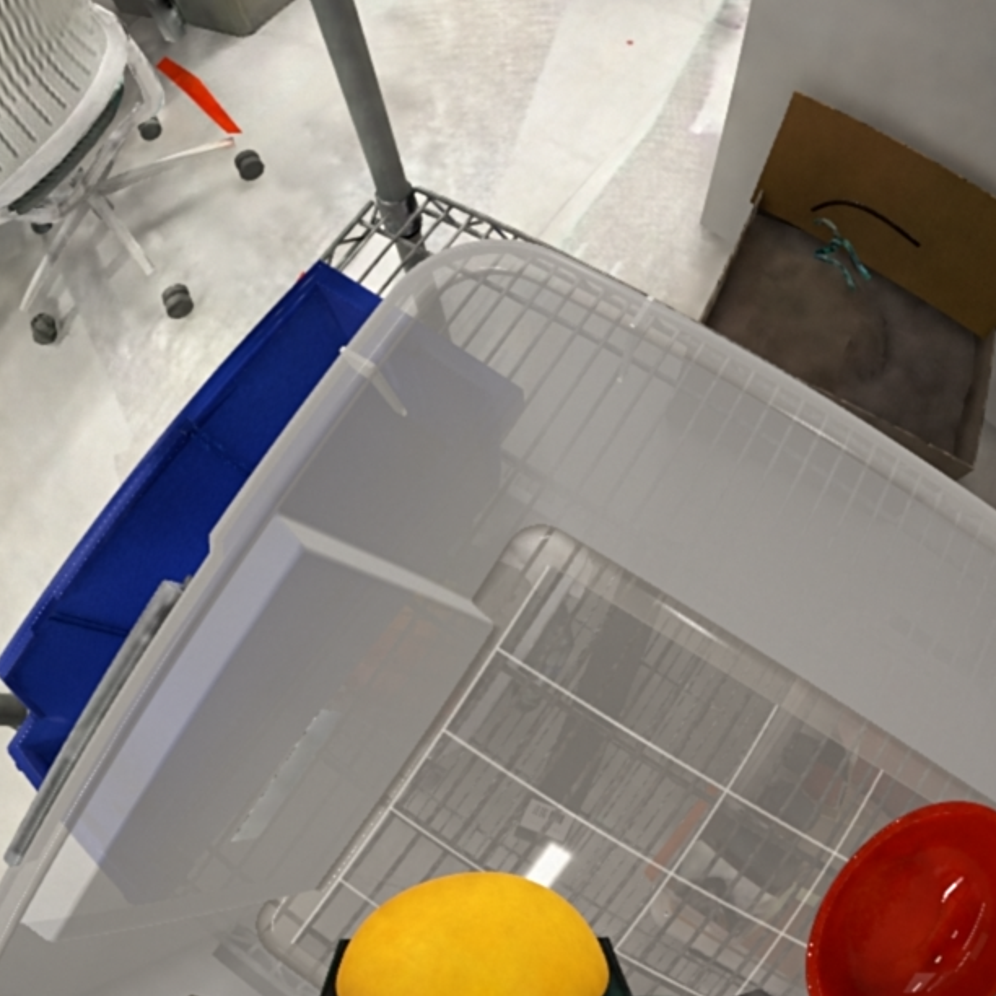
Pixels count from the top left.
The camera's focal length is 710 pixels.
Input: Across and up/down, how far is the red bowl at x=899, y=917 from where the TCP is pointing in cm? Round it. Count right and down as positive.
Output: [27, 13]
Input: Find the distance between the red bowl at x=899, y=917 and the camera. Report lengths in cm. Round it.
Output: 33
